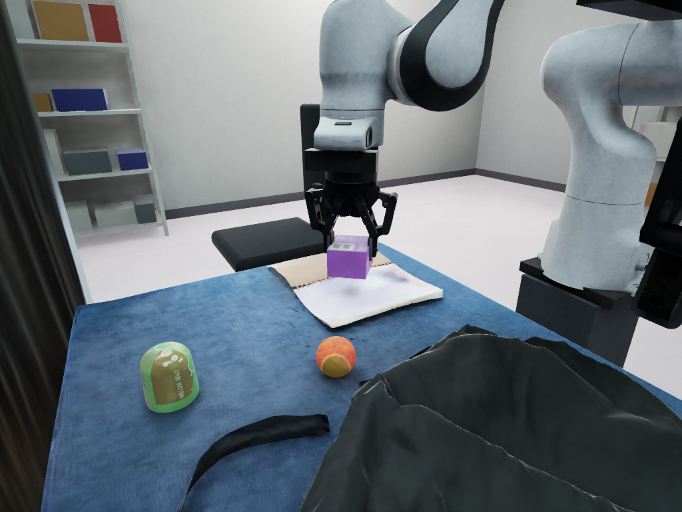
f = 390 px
Distance of the purple box near x=340, y=263 from the lens, in cm?
Answer: About 58.8 cm
In this picture, how far from the camera is the green patterned container near x=186, y=385, in cm?
Answer: About 42.0 cm
Where along the depth axis is pixel x=391, y=459, counting from the camera, in cm?
Answer: About 26.9 cm
Range to the spiral notebook near x=401, y=289, in cm?
Answer: About 64.1 cm
